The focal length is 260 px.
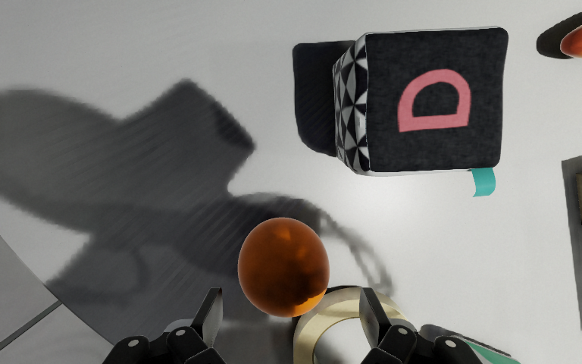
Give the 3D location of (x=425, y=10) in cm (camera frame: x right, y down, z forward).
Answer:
(10.4, -13.3, 20.3)

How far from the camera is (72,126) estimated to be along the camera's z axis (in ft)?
0.70

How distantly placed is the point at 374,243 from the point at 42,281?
0.30 meters

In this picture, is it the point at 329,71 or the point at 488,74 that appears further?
the point at 329,71

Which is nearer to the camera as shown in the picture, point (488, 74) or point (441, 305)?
point (488, 74)

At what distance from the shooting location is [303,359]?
0.768 feet

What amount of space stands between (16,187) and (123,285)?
120mm

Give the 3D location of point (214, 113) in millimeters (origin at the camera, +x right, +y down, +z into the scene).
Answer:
(-62, -56, 213)

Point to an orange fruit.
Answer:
(270, 257)

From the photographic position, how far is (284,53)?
20.6 centimetres

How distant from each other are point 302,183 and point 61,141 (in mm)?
201

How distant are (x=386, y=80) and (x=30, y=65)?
0.864ft

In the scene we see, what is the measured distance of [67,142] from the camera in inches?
8.44

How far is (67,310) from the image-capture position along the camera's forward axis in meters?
0.52

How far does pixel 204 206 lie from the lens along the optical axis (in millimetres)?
226

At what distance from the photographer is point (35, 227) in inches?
8.89

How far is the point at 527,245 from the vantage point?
0.24 metres

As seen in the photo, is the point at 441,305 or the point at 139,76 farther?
the point at 441,305
